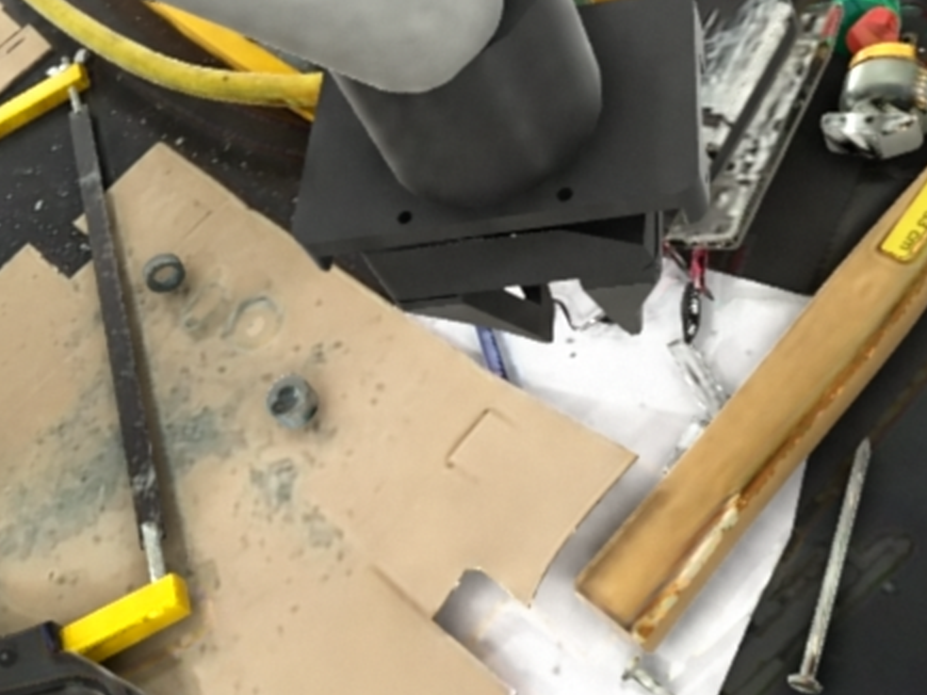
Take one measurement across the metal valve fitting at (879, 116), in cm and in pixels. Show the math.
Real size ≈ 4.4 cm
Endpoints: (860, 155), (916, 47)
Size in the image = sqrt((916 - 860)^2 + (155 - 47)^2) = 122 px
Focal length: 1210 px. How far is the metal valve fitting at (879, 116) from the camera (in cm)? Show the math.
Distance = focal length * real size / size in the image = 1210 * 4.4 / 122 = 43.6 cm
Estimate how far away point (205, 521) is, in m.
0.486
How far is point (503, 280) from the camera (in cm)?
30.4
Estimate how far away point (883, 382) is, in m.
0.422
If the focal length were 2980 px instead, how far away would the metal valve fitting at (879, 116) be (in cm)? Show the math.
Distance = focal length * real size / size in the image = 2980 * 4.4 / 122 = 107.5 cm
